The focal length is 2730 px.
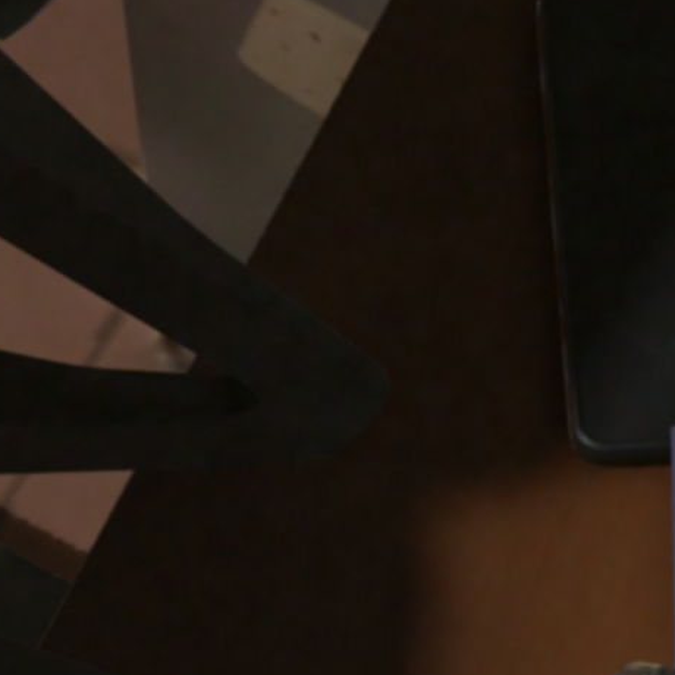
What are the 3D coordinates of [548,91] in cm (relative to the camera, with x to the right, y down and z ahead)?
(6.4, -7.4, 82.3)

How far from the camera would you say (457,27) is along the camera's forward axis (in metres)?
0.850

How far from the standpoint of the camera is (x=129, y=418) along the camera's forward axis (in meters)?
0.306

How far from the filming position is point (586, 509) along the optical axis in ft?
2.482

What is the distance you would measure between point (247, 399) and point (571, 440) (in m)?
0.461

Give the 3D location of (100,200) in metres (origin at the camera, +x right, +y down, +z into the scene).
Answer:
(-0.024, -0.014, 0.278)

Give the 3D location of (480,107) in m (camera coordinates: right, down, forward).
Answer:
(0.044, -0.070, 0.832)

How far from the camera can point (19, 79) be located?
27.7 centimetres

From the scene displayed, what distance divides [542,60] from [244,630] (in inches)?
8.18

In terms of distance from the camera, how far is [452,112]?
2.729ft

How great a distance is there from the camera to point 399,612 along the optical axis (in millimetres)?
740

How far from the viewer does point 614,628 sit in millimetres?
737

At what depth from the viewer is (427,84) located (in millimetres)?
838

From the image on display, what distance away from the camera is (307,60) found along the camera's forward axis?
1.528m
